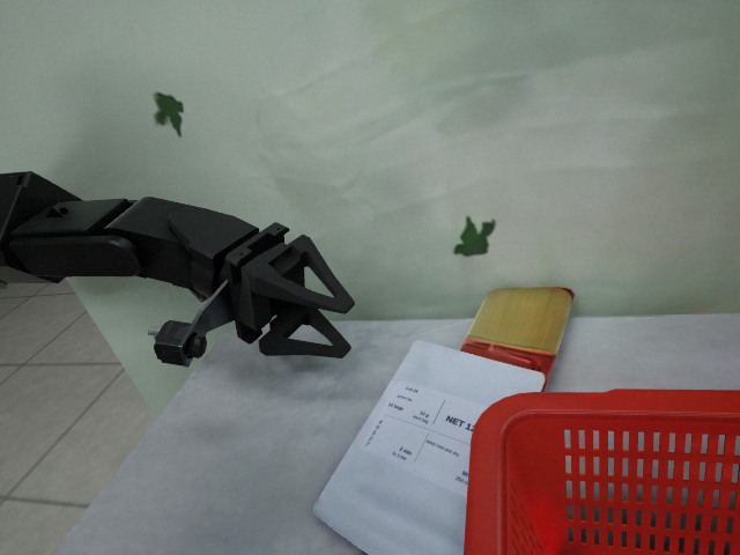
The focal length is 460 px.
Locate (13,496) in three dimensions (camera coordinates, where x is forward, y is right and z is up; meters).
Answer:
(1.421, -1.105, -0.678)

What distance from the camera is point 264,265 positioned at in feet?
1.19

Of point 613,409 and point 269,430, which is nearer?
point 613,409

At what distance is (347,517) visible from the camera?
0.33m

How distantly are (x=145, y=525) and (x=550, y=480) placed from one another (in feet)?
1.02

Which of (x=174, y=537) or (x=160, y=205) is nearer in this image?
(x=174, y=537)

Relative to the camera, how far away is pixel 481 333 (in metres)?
0.44

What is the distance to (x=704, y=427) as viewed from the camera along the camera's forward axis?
0.23 m

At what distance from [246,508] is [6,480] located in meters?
1.63

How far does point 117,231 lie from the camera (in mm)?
420

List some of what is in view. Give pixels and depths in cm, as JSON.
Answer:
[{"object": "red plastic basket", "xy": [507, 458], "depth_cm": 23.5}]

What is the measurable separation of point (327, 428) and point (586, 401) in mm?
234

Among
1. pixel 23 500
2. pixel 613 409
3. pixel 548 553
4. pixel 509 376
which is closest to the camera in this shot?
pixel 613 409

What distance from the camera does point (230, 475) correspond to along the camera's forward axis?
15.32 inches

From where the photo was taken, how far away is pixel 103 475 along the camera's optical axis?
55.69 inches

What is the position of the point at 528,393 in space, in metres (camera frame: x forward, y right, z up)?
(0.263, 0.091, -0.067)

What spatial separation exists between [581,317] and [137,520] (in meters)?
0.44

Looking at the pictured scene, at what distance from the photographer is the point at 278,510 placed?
35.2cm
